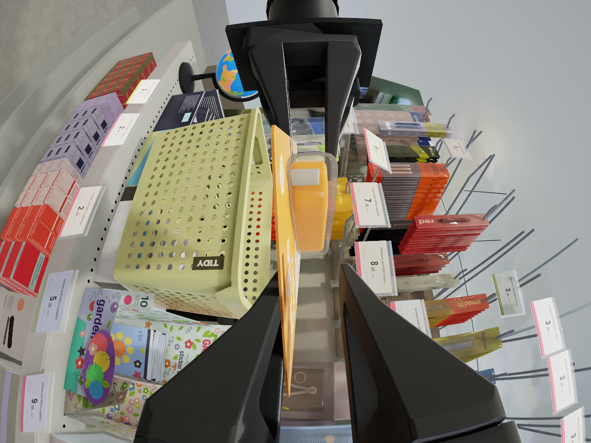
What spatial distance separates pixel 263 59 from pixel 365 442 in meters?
0.18

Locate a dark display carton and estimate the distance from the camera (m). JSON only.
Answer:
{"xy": [183, 111], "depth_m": 0.543}

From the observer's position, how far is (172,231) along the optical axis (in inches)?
13.26

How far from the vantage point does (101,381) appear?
0.801 ft

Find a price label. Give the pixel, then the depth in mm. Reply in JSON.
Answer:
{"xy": [38, 384], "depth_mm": 197}

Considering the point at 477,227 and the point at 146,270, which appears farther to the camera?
the point at 477,227

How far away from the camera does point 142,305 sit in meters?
0.30

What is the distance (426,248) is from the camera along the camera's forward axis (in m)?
0.52

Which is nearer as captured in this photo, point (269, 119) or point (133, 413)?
point (269, 119)

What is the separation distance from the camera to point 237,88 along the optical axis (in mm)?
628

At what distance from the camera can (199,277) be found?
0.996 feet

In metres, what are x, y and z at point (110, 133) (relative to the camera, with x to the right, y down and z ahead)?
(-0.327, -0.156, 0.425)

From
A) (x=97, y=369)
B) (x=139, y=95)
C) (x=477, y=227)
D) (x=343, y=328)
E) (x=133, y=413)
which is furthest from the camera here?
(x=139, y=95)

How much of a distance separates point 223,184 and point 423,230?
0.33 meters

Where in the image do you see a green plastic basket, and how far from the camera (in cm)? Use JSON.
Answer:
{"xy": [220, 281], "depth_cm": 30.0}

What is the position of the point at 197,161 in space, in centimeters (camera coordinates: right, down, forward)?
(-13.8, -8.5, 38.9)

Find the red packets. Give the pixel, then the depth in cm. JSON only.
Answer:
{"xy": [454, 222], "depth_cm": 45.5}

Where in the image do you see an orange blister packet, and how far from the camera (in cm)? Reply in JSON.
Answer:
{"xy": [298, 234], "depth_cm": 15.4}

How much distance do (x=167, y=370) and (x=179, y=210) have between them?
29.4 cm

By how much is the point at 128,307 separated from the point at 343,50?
34.6cm

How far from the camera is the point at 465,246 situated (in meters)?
0.52

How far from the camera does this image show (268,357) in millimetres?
69
